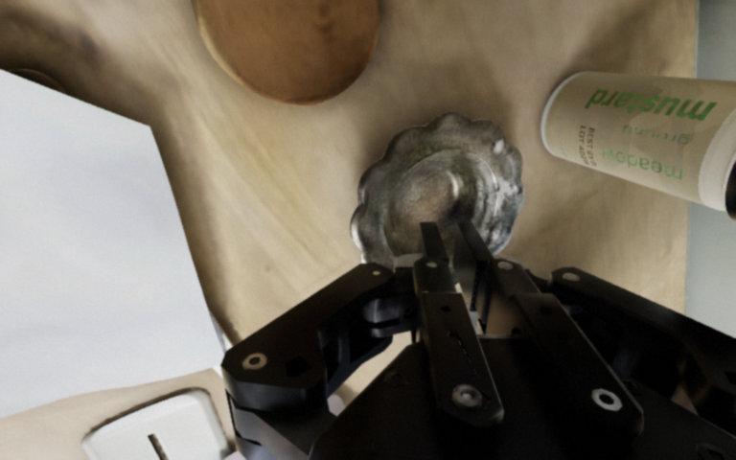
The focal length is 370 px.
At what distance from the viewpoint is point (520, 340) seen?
3.69 inches

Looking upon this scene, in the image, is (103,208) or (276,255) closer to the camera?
(103,208)

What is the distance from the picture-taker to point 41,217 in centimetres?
13.7

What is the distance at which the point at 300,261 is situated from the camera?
0.630ft

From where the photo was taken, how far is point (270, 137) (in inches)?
6.40

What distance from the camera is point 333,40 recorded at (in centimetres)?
15.1

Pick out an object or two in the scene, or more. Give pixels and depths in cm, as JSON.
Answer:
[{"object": "small jar", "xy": [683, 152], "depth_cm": 14.0}]

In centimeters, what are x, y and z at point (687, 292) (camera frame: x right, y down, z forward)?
(29.3, 5.8, 34.3)

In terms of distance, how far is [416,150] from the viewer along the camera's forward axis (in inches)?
6.42

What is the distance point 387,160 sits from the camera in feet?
0.522

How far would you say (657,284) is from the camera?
0.314 m

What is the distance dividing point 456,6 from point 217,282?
0.169 m

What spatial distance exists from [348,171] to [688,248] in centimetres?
31.2

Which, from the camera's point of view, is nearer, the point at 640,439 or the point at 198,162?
the point at 640,439

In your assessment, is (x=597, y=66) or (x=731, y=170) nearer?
(x=731, y=170)

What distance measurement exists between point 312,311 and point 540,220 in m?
0.189

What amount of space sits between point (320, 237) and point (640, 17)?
0.681 feet

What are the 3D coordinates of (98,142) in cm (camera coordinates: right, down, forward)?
(-9.4, -3.0, 13.0)
